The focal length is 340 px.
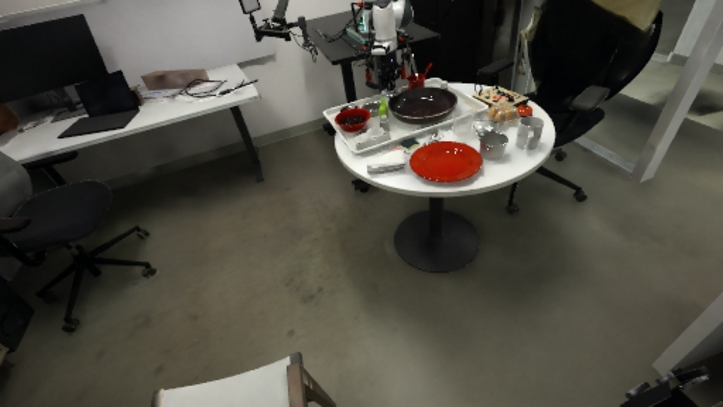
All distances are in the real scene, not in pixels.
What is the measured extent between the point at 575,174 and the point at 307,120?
215.7 centimetres

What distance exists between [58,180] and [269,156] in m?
1.376

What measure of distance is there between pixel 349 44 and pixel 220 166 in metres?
1.638

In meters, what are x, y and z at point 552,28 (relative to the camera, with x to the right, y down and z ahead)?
(1.062, -0.968, 1.865)

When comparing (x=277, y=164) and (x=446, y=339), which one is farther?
(x=277, y=164)

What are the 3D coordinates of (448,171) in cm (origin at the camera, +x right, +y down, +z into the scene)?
(31.1, -11.4, 120.2)

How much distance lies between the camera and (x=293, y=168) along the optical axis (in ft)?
8.829

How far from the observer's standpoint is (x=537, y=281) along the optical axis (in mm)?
1646

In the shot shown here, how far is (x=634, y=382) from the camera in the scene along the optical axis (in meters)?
1.274

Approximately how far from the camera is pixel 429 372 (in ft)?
4.589

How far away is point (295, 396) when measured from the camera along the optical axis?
0.821 m

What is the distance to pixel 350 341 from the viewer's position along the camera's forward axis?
154.6cm

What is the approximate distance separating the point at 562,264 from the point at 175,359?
1949 mm

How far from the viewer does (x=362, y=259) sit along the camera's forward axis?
1.900m

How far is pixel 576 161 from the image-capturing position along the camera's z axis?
228.9 cm

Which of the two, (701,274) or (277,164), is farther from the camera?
(277,164)

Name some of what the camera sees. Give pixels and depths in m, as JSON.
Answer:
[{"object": "red plate", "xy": [461, 163], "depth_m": 1.230}, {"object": "grey mug", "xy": [528, 134], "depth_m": 1.177}, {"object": "dark frying pan", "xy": [427, 102], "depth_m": 1.621}, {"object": "office chair", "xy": [21, 236], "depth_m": 1.584}]

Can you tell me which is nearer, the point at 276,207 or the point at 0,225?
the point at 0,225
